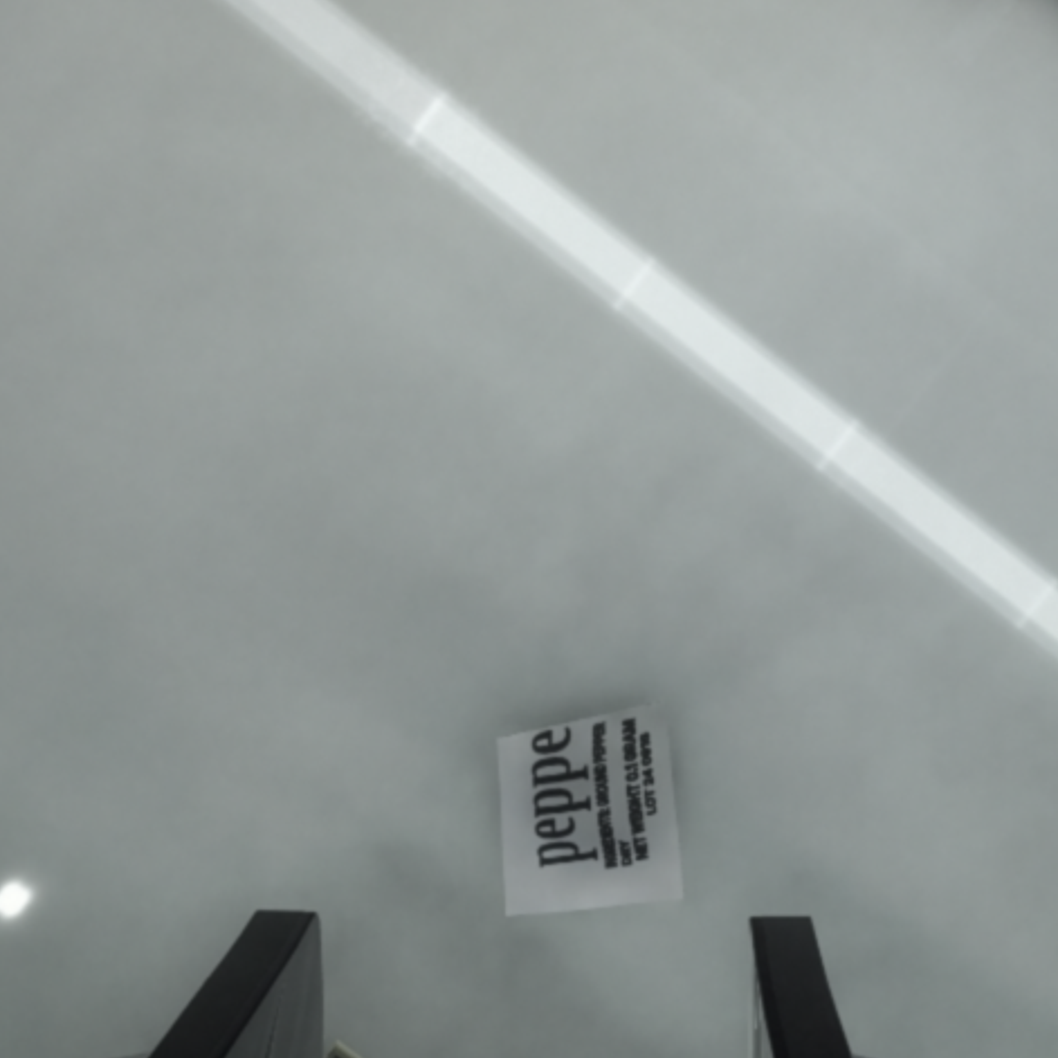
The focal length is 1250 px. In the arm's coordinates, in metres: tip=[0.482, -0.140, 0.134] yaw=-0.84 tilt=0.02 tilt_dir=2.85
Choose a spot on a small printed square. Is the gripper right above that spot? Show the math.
Small printed square: pixel (569, 812)
Spot straight below the gripper: (571, 851)
Gap right in the picture ≈ 0.000 m
Gap up in the picture ≈ 0.006 m
Picture right, in the arm's axes = (cos(yaw), sin(yaw)) = (cos(-0.84), sin(-0.84)) = (0.667, -0.745)
Picture up, in the arm's axes = (-sin(yaw), cos(yaw)) = (0.745, 0.667)
Move = gap right × picture right + gap up × picture up = 0.000 × (0.667, -0.745) + 0.006 × (0.745, 0.667) = (0.004, 0.004) m
New position = tip + move = (0.482, -0.140) + (0.004, 0.004) = (0.486, -0.136) m
Length of the move = √(0.004² + 0.004²) = 0.006 m
Lined up (within 0.02 m)? 0.006 < 0.02, so yes
